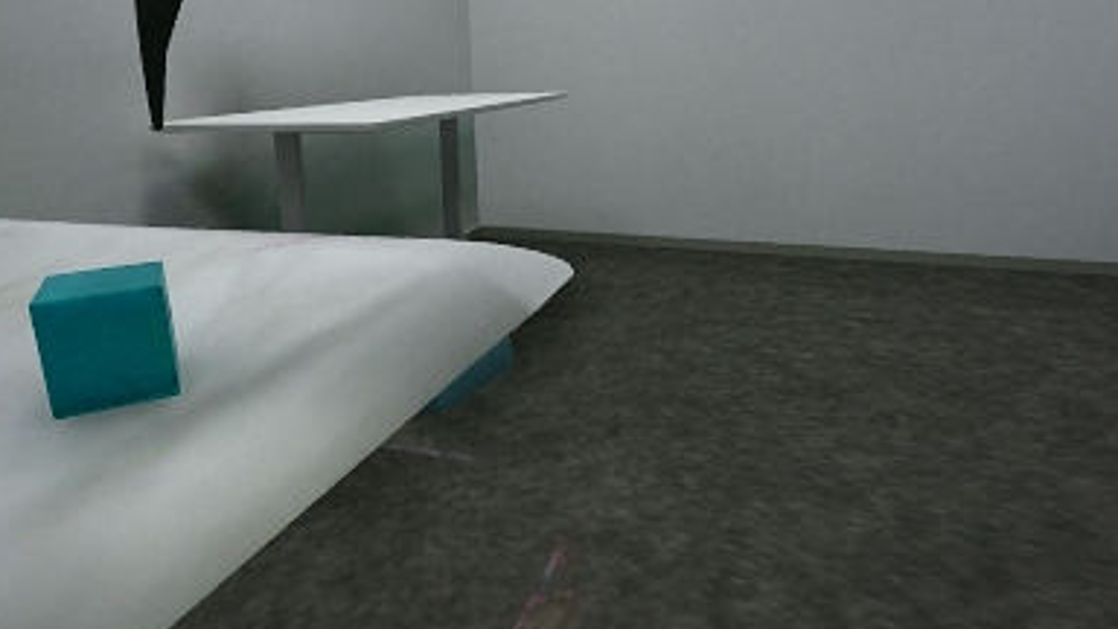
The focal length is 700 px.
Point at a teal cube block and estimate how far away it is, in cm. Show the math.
Position in the image: (112, 310)
Edges: (93, 271), (116, 407)
Apparent size = √((116 − 93)² + (407 − 271)²) = 138 px
Actual size ≈ 5.0 cm
Depth = focal length × actual size / apparent size = 700 × 5.0 / 138 = 25.4 cm
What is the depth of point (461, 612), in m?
1.107
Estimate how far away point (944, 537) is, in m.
1.233
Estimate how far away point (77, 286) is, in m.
0.245
